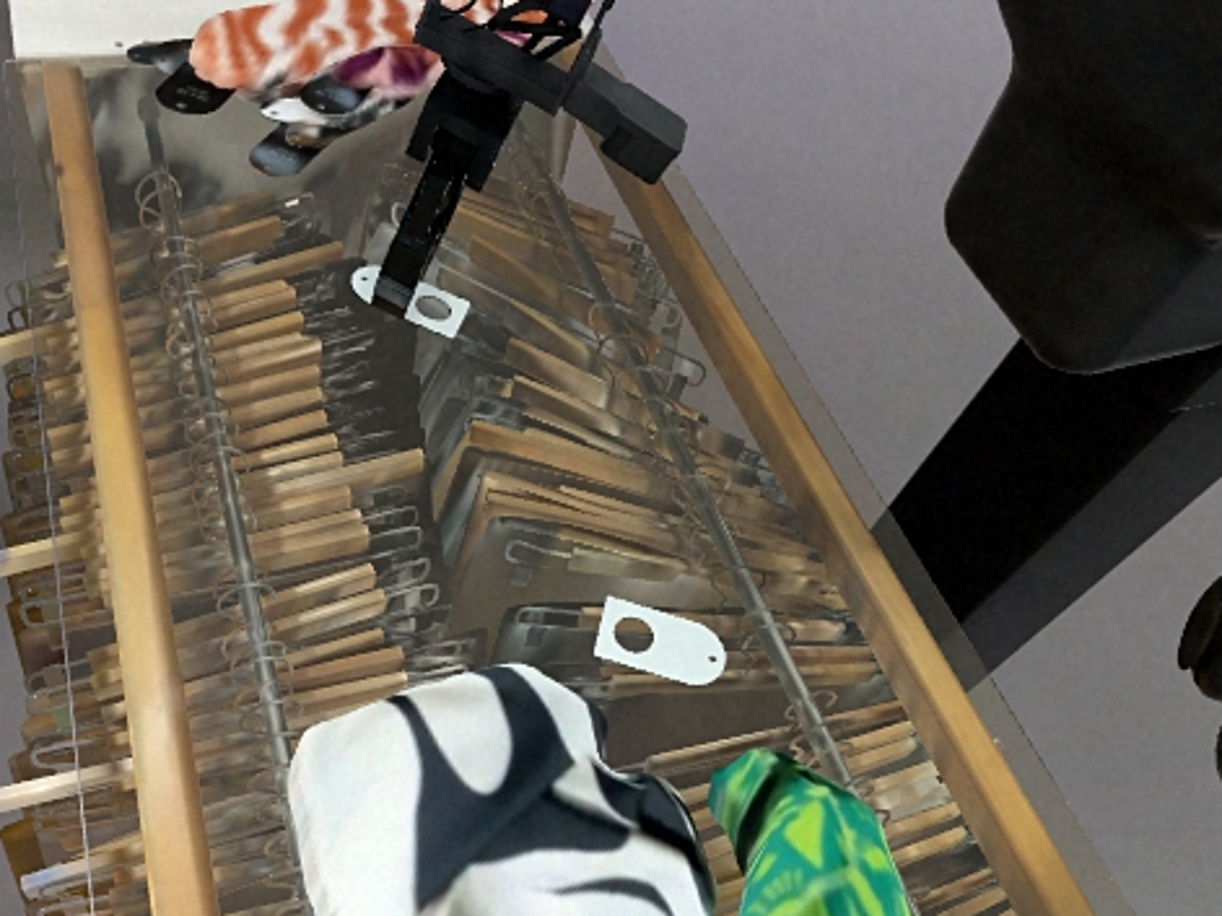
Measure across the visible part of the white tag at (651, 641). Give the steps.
Actual size ≈ 8.8 cm
Endpoints: (599, 625), (723, 663)
Size in pixels = √((723 - 599)² + (663 - 625)²) = 130 px
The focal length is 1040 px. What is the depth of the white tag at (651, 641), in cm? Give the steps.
Distance from the camera = focal length · actual size / size in pixels = 1040 · 8.8 / 130 = 70.4 cm
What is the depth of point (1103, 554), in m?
1.002
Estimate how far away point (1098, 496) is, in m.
0.878
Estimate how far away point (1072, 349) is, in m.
0.662
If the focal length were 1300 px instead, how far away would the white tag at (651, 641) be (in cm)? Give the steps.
Distance from the camera = focal length · actual size / size in pixels = 1300 · 8.8 / 130 = 88.0 cm
